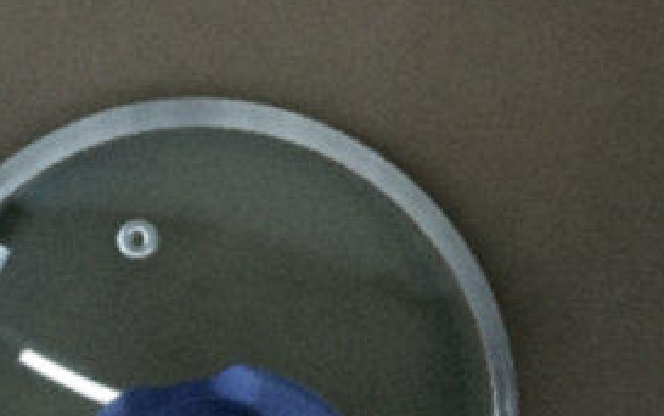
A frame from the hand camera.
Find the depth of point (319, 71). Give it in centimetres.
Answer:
15
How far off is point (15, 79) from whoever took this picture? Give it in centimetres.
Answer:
12
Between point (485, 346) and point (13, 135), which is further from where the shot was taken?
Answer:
point (485, 346)
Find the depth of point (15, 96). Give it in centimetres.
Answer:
12
